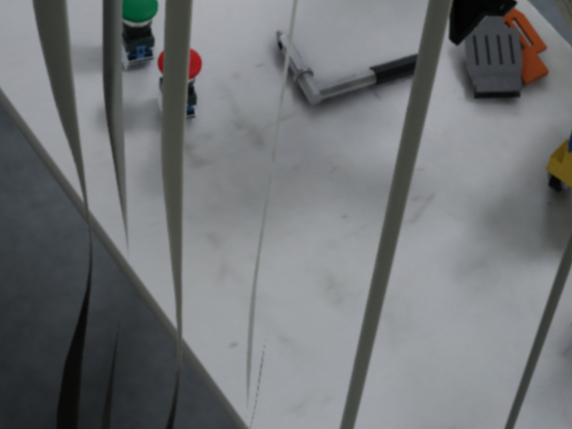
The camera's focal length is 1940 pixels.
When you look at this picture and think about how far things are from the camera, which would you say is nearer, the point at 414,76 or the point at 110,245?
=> The point at 414,76
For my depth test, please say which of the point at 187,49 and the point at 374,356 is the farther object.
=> The point at 374,356
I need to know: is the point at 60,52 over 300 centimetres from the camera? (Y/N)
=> N
